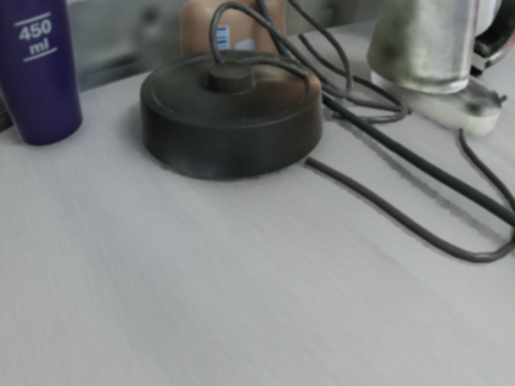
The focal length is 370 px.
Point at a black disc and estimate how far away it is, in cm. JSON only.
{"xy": [196, 123], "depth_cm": 23.9}
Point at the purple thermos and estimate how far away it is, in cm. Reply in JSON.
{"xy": [23, 45], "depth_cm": 23.5}
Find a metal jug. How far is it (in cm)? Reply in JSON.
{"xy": [440, 20], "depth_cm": 28.0}
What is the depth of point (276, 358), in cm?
15.1
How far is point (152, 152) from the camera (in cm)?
27.2
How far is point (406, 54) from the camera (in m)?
0.308
